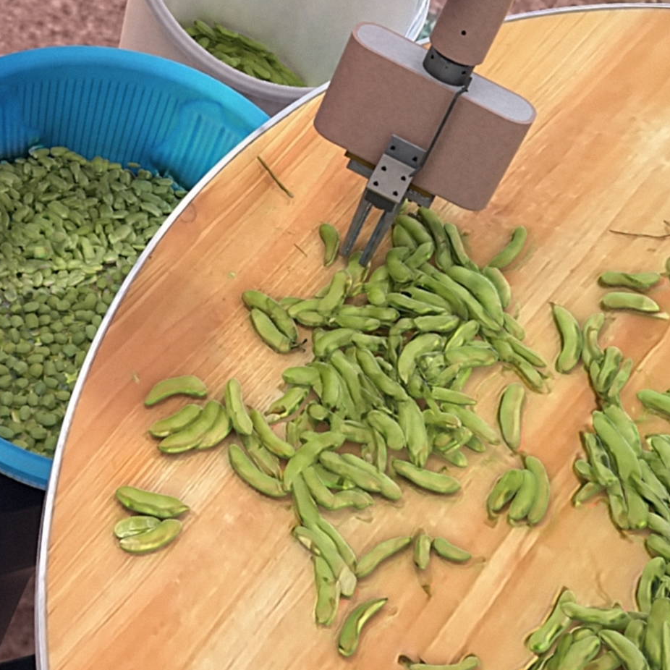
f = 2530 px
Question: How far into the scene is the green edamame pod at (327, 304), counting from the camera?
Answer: The depth is 1.89 meters.

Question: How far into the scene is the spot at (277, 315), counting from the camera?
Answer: The depth is 1.88 meters.

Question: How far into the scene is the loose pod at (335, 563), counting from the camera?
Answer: The depth is 1.79 meters.

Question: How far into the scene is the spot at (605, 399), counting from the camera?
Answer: The depth is 1.92 meters.

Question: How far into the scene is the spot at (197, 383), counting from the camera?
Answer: The depth is 1.84 meters.

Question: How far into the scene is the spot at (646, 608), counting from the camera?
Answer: The depth is 1.84 meters.

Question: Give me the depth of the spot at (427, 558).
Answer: That's 1.81 meters.

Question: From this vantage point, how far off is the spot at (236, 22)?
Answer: The camera is 2.91 meters from the spot at (236, 22).

